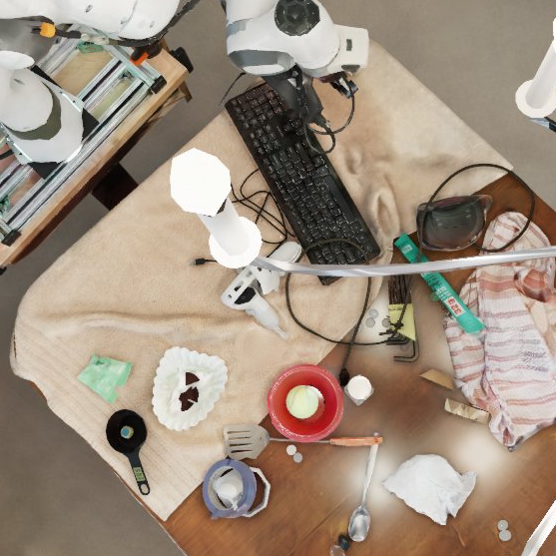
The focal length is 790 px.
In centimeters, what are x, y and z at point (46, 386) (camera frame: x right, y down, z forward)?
(-47.6, 22.4, 162.5)

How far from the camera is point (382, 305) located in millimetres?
1597

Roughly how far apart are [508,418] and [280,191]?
2.091ft

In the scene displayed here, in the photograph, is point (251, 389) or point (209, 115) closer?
point (251, 389)

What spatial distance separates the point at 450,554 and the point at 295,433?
0.366 meters

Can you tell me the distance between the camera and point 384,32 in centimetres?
253.7

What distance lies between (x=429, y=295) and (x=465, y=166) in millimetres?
281

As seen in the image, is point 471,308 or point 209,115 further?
point 209,115

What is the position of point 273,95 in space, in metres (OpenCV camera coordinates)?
(-0.011, -0.392, 1.689)

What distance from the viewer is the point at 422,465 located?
4.934 ft

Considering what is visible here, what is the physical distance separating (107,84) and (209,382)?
2.293ft

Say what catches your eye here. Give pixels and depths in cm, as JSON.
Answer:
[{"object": "white crumpled tissue", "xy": [430, 472], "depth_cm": 149.9}, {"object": "black keyboard", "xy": [313, 199], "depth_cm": 163.2}, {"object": "long green packet", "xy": [438, 282], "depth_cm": 157.2}]

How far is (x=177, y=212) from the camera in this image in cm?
166.9

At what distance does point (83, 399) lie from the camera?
1612mm

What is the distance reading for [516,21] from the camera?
2.495 meters

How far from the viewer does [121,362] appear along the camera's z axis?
1612mm

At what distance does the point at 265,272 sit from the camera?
154.7 cm

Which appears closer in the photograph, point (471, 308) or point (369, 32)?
point (471, 308)
